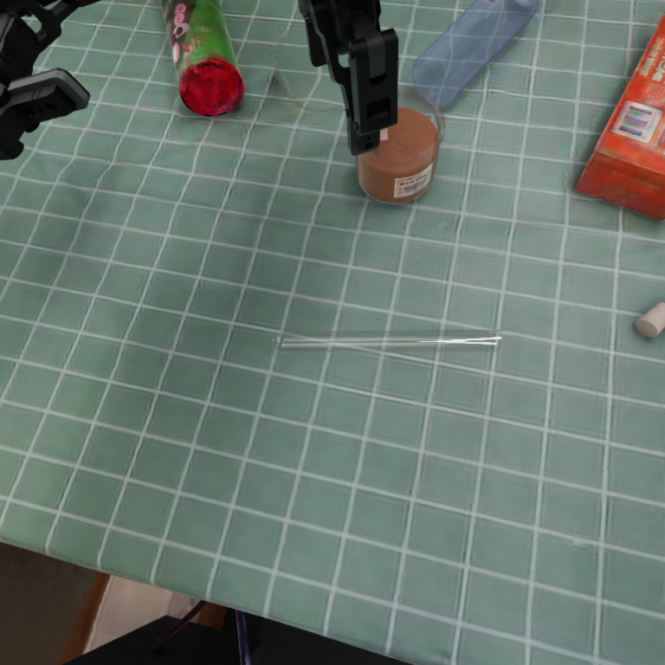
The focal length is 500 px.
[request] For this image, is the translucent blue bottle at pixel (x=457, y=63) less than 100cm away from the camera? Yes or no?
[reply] yes
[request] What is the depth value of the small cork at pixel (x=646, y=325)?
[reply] 41.7cm
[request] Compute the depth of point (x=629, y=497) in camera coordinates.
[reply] 38.6cm
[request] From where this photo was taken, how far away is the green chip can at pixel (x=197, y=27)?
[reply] 51.0cm
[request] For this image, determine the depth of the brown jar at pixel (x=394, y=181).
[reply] 45.7cm
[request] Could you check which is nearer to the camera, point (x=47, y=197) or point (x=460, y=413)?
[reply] point (x=460, y=413)
